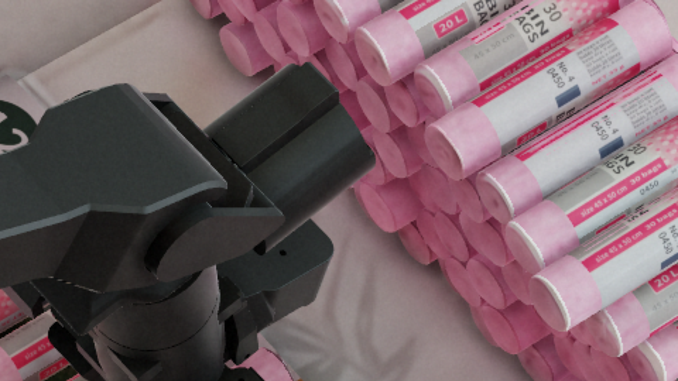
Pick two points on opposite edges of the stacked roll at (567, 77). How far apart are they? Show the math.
Physical span ≈ 12.4 cm
Endpoints: (433, 158), (665, 20)
Apparent span = √((665 − 433)² + (158 − 20)²) = 270 px
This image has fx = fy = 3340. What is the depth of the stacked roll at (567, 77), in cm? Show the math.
Depth = focal length × physical span ÷ apparent span = 3340 × 12.4 ÷ 270 = 153.4 cm
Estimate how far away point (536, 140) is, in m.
1.482
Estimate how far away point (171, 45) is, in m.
1.686
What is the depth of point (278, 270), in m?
1.447
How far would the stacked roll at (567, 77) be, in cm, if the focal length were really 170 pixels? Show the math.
Depth = focal length × physical span ÷ apparent span = 170 × 12.4 ÷ 270 = 7.8 cm
